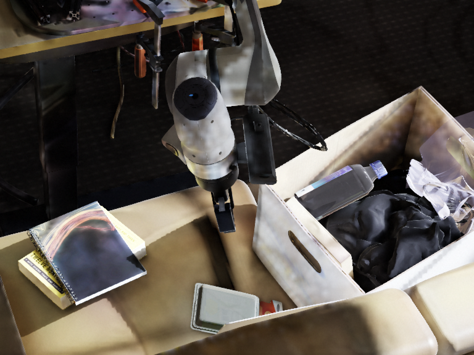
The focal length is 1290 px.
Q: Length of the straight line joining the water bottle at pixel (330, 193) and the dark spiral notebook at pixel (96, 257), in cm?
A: 46
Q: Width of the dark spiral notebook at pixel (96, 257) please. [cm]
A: 16
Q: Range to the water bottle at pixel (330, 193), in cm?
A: 247
